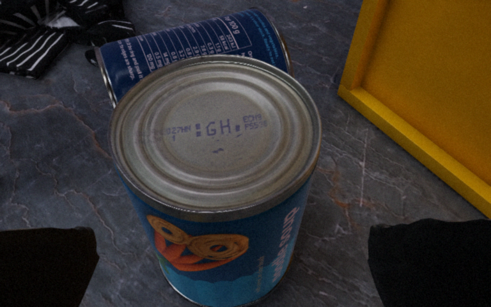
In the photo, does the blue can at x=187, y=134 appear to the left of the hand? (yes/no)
Yes.
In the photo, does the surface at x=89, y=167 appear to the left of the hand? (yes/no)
Yes.
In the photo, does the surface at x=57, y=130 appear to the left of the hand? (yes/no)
Yes.
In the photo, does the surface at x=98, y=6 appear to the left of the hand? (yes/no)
Yes.
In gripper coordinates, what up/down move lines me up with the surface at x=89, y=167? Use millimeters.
Down by 68 mm.
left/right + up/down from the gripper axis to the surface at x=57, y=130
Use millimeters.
Left by 144 mm / down by 54 mm.
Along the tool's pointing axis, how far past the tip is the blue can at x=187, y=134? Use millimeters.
~45 mm.
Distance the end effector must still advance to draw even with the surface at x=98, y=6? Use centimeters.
~27.8 cm.
